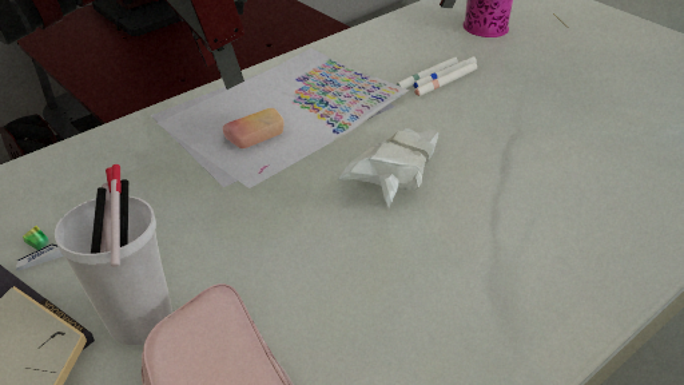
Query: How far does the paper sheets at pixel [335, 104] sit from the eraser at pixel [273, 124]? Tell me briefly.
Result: I'd say 0.116 m.
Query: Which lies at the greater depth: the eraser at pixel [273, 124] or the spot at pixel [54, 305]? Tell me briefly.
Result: Looks like the eraser at pixel [273, 124].
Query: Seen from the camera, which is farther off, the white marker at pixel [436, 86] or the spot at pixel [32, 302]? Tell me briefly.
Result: I think the white marker at pixel [436, 86].
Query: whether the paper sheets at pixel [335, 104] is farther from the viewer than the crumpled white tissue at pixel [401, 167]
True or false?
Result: true
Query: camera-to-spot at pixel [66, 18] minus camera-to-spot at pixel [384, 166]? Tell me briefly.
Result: 0.665 m behind.
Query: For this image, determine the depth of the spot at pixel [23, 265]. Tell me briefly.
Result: 0.762 m, roughly.
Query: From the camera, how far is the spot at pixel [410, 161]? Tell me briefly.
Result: It's roughly 0.811 m from the lens.
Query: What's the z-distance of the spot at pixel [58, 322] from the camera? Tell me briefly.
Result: Roughly 0.677 m.
